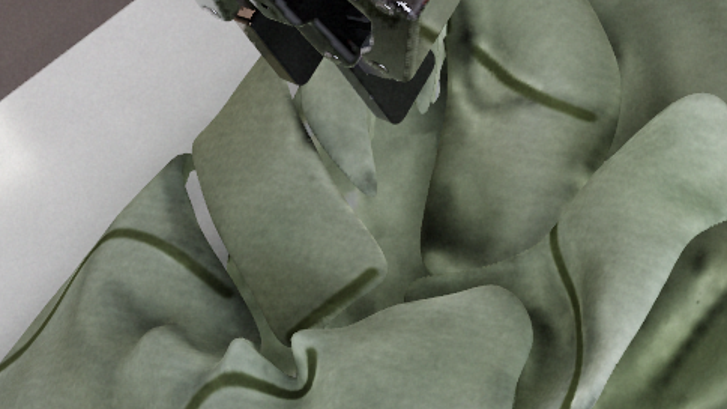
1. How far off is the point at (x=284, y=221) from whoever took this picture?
approximately 78.0 cm
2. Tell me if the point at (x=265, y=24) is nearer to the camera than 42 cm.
no
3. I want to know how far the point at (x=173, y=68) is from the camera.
approximately 90.1 cm
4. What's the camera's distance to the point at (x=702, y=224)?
approximately 74.9 cm
